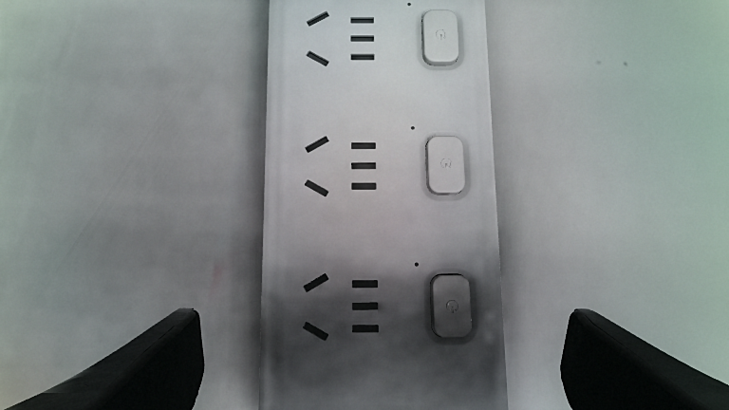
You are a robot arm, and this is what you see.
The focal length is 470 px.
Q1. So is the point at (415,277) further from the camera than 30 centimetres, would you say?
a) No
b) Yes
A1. a

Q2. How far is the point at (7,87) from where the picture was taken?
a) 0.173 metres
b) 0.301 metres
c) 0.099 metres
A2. a

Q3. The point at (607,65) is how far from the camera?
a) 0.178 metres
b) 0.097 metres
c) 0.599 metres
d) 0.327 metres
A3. a

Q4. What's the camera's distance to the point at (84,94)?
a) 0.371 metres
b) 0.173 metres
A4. b

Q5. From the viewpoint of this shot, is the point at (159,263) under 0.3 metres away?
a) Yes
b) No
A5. a

